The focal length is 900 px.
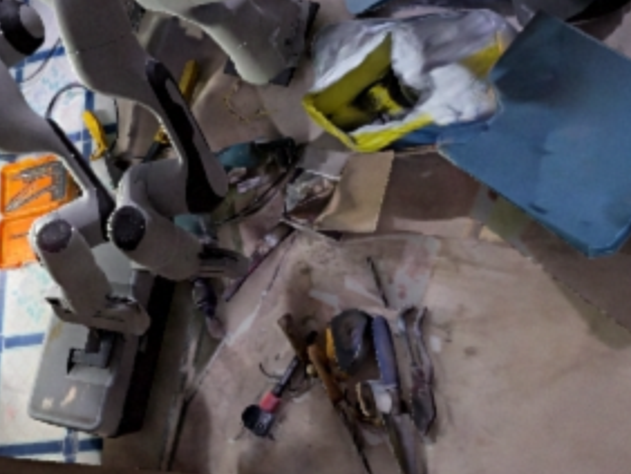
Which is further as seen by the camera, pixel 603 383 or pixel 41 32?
pixel 41 32

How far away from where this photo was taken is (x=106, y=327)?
5.614 feet

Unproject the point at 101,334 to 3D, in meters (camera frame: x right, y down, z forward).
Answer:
(-0.427, 0.194, 1.769)

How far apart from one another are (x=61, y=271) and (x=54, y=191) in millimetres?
599

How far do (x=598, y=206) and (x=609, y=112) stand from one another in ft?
0.564

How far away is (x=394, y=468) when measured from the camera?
165.1 centimetres

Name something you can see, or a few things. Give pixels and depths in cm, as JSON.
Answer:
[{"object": "grey rounded box", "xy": [74, 374], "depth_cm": 176.7}, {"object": "plastic bag", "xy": [381, 86], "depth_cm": 182.0}, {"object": "blue rectangular slab", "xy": [562, 128], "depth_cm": 160.3}]

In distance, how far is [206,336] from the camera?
1.869 m

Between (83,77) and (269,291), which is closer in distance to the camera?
(83,77)

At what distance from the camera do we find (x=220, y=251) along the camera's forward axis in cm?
152.3

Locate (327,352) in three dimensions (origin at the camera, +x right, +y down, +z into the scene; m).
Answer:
(0.022, 0.222, 1.722)

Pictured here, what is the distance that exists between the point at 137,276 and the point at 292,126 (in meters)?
0.468

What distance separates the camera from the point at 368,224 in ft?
5.514

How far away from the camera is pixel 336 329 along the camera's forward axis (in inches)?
67.56

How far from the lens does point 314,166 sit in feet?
5.758

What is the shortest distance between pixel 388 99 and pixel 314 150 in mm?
185

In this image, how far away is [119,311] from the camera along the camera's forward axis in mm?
1649
